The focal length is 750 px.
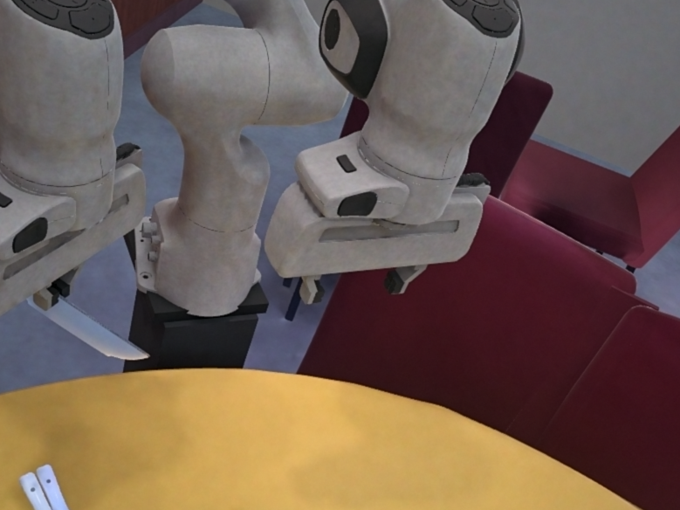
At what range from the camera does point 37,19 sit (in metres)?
0.48

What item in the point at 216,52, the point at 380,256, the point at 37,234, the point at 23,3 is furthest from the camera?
the point at 216,52

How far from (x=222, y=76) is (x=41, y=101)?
33.6cm

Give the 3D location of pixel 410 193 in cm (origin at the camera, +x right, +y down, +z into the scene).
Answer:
(5.5, -4.8, 58.4)

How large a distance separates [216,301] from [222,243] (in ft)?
0.33

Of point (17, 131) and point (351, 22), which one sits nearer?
point (17, 131)

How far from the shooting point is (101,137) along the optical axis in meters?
0.55

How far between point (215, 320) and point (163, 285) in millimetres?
90

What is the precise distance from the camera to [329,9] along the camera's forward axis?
61.1 centimetres

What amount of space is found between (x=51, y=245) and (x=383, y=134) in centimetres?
28.7

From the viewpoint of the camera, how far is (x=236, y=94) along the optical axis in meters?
0.83

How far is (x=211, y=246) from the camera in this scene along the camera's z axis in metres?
0.98

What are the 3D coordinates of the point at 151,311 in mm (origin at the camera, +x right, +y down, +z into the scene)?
(-260, 78, 1020)

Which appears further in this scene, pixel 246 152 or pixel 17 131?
pixel 246 152

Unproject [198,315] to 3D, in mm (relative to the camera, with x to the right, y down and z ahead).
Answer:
(-200, 86, 1045)

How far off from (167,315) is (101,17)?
0.57 metres

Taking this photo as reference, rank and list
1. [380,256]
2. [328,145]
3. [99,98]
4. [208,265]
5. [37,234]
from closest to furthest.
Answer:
[99,98] < [37,234] < [328,145] < [380,256] < [208,265]

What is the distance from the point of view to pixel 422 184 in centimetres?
57.9

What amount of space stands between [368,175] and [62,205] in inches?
9.18

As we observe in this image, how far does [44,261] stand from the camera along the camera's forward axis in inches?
23.94

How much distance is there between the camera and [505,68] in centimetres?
53.9

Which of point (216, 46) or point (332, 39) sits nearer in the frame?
point (332, 39)

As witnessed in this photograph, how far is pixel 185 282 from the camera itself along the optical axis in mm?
1013
